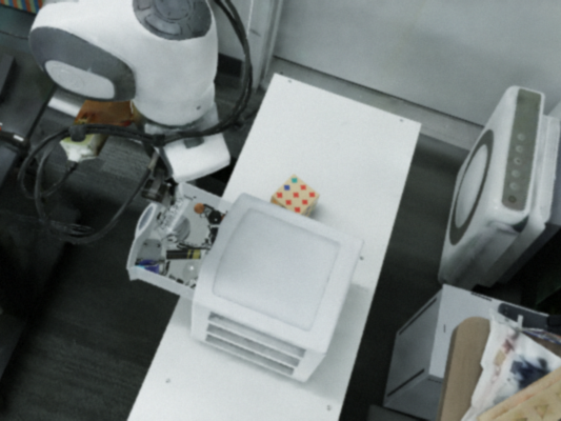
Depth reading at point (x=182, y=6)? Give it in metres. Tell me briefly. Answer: Roughly 0.61 meters.
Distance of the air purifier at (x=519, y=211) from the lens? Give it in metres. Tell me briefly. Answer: The air purifier at (x=519, y=211) sits about 1.66 meters away.
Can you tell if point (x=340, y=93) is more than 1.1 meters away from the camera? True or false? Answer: True.
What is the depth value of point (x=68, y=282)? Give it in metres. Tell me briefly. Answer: 1.95 meters from the camera.
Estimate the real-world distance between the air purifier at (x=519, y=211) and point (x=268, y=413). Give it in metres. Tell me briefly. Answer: Approximately 0.91 meters.
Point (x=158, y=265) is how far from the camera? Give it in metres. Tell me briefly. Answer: Looks like 0.98 meters.
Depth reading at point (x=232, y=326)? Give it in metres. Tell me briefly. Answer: I'd say 0.96 meters.
